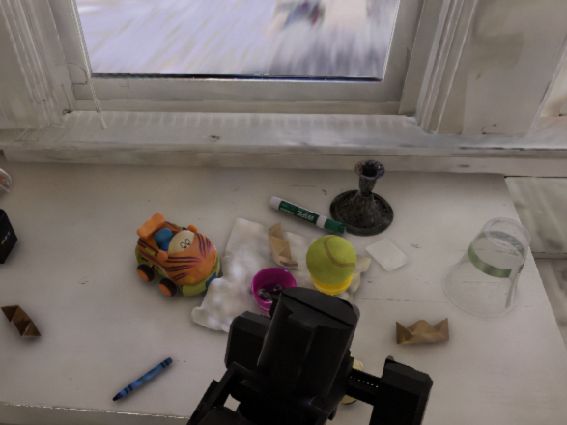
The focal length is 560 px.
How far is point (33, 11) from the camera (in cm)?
83.0
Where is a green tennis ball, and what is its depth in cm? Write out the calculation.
Position in the image: (328, 254)
Endpoints: (313, 242), (348, 277)
Span in the image = sqrt((348 - 313)**2 + (277 - 242)**2) = 49 px
Actual span ~ 6.0 cm
Depth = focal length * actual span / span in the image = 560 * 6.0 / 49 = 68.6 cm
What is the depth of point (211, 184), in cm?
92.2
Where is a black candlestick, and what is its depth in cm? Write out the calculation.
Position in the image: (365, 196)
Endpoints: (352, 190), (393, 217)
Span in the image = sqrt((393 - 352)**2 + (217 - 190)**2) = 49 px
Actual span ~ 7.6 cm
Depth = focal length * actual span / span in the image = 560 * 7.6 / 49 = 86.9 cm
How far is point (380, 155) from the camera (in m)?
0.878
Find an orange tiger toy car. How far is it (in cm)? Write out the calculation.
Position in the image: (179, 265)
Endpoints: (136, 231), (211, 281)
Span in the image = sqrt((211 - 136)**2 + (281 - 231)**2) = 90 px
Actual span ~ 12.3 cm
Depth = focal length * actual span / span in the image = 560 * 12.3 / 90 = 76.5 cm
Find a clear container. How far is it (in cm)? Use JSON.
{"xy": [486, 289], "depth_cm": 70.1}
